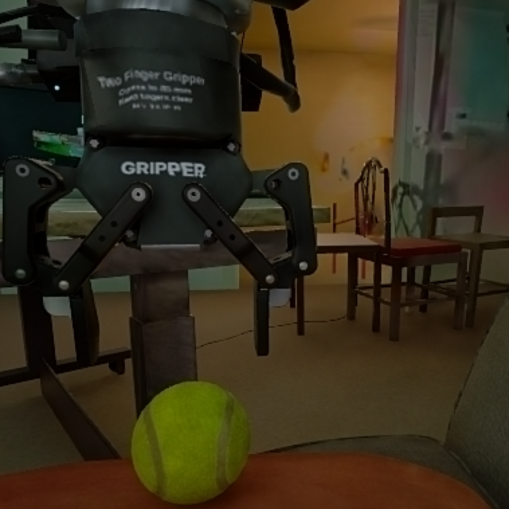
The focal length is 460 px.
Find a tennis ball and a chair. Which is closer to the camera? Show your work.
Tennis ball: at (180, 443), depth ≈ 22.4 cm
Chair: at (403, 255), depth ≈ 215.3 cm
Comparison: 22.4 < 215.3
Answer: tennis ball
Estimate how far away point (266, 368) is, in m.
1.881
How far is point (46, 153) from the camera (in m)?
0.782
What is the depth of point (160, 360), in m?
0.695
